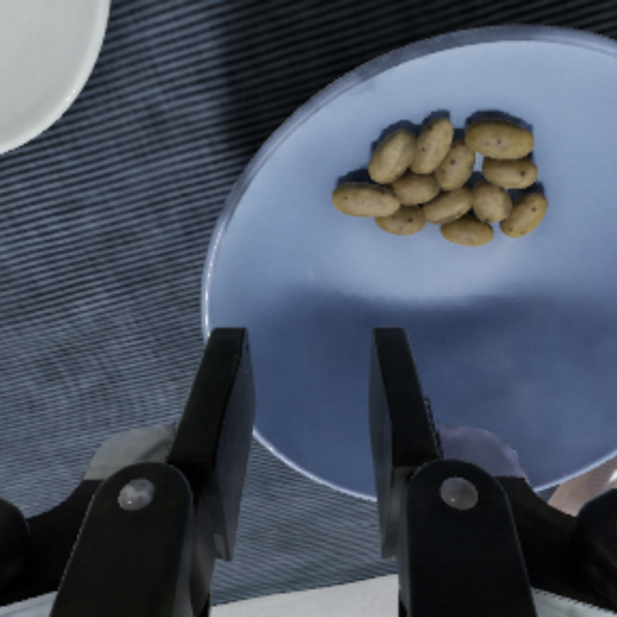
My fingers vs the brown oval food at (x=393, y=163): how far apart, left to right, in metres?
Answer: right by 0.026 m
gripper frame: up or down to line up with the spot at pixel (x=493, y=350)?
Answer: down
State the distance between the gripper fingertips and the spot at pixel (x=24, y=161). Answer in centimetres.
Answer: about 15.3 cm
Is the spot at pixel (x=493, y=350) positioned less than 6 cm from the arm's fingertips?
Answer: no
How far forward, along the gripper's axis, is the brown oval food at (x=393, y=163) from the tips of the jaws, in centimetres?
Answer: about 9.1 cm
